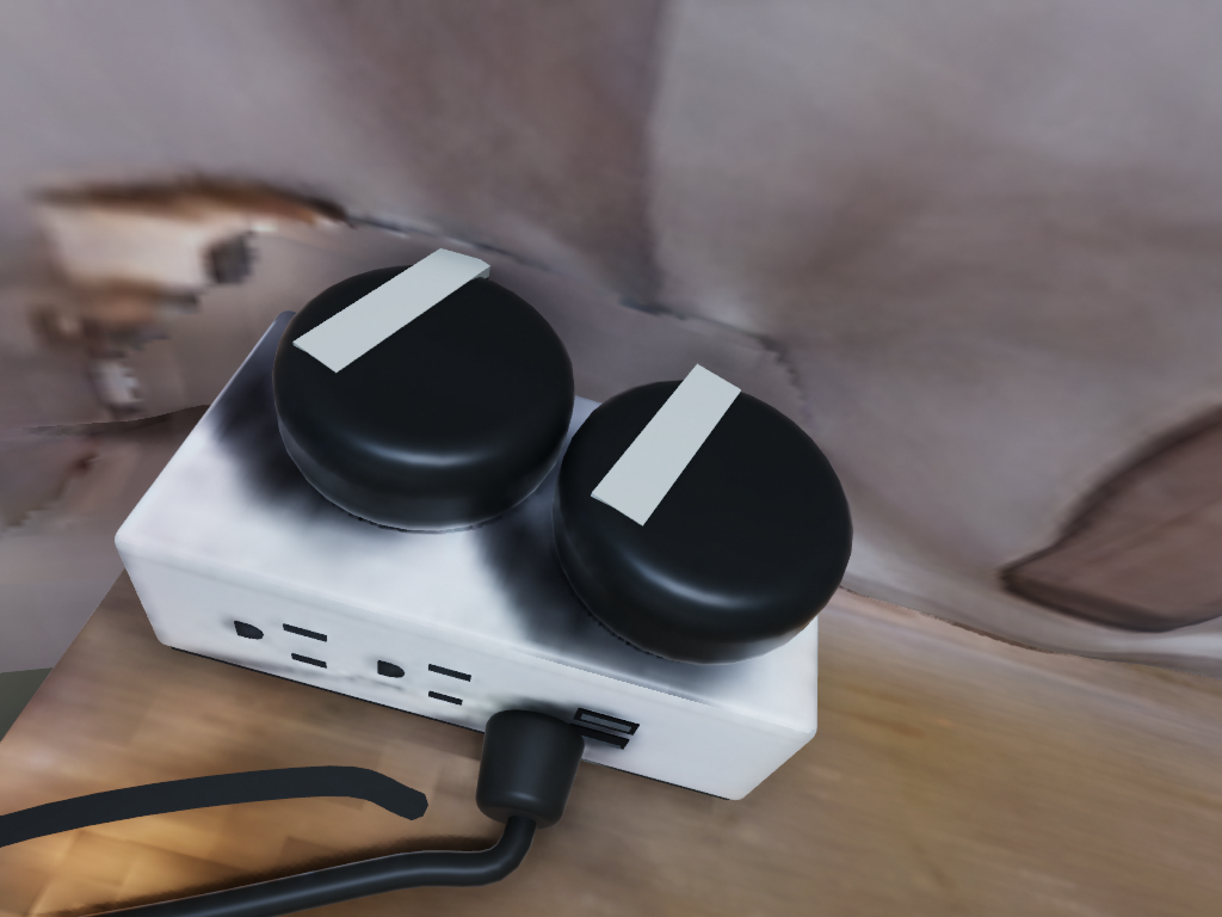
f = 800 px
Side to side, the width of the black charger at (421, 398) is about 6 centimetres.
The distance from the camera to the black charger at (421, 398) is 15 centimetres.
